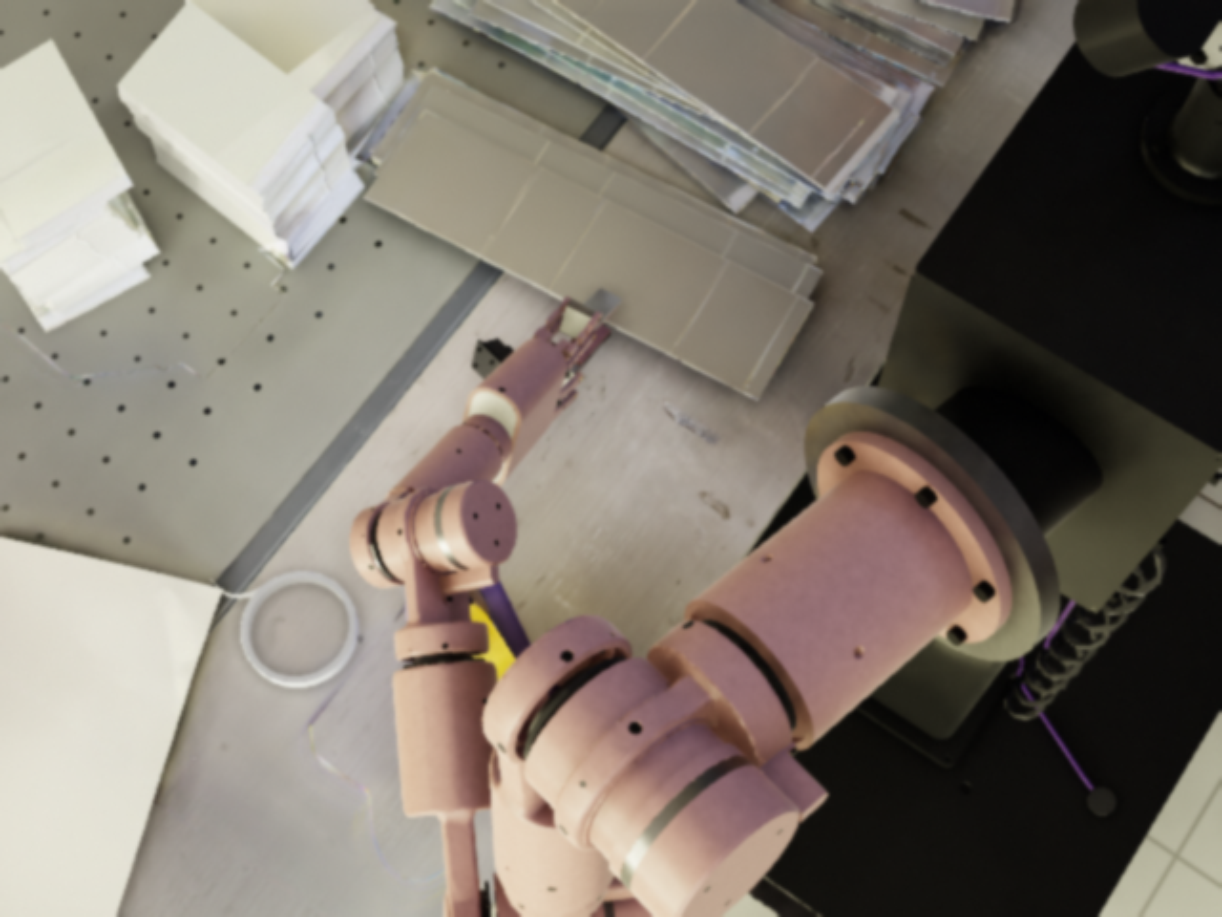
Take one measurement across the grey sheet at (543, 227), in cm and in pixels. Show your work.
Real size: about 37.2 cm
Edges: (395, 151), (786, 352)
Apparent size = sqrt((786 - 395)^2 + (352 - 151)^2) = 440 px
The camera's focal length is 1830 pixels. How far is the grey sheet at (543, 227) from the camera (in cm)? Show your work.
Depth = focal length * real size / apparent size = 1830 * 37.2 / 440 = 154.7 cm
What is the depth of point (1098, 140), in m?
0.941
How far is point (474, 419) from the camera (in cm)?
131.5
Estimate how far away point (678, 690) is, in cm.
87.7
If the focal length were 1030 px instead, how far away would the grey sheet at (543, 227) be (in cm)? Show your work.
Depth = focal length * real size / apparent size = 1030 * 37.2 / 440 = 87.1 cm
